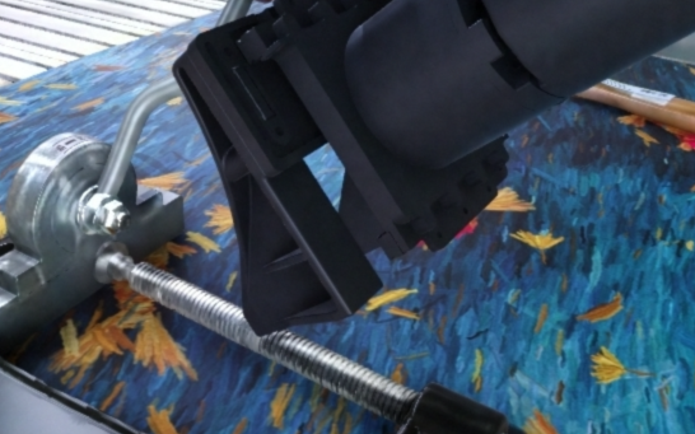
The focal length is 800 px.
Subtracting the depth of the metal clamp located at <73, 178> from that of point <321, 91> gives -151 millimeters.
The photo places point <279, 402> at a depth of 382 millimeters.
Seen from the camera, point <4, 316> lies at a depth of 391 millimeters.
